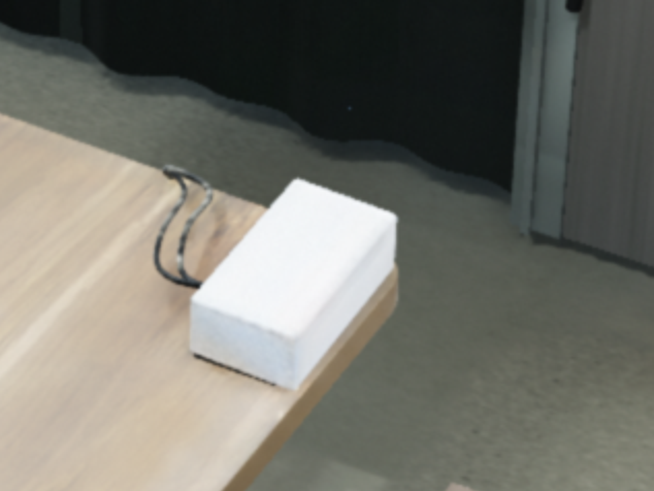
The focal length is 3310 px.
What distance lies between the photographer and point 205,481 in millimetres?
1954

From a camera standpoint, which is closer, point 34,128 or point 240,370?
point 240,370

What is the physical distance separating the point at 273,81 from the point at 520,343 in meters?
0.446

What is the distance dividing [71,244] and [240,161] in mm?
1566

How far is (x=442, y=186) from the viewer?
3663mm

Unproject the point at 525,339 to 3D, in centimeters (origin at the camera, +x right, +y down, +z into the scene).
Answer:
(20.7, 9.8, 345.9)

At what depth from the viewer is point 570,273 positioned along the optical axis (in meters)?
3.547

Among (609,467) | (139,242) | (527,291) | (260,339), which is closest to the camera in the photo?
(260,339)

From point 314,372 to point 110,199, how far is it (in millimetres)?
218

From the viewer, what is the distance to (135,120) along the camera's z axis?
12.297 ft

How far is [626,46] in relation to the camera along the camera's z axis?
3374 mm

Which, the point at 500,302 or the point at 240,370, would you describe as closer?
the point at 240,370

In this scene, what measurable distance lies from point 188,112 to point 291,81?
165 mm

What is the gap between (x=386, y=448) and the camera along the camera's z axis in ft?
10.892

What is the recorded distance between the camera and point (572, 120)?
11.358 ft

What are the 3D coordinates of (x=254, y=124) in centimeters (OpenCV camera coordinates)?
(-8.2, -13.6, 374.7)

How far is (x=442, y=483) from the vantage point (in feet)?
10.764

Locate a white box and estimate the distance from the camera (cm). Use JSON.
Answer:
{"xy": [267, 306], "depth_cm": 200.9}
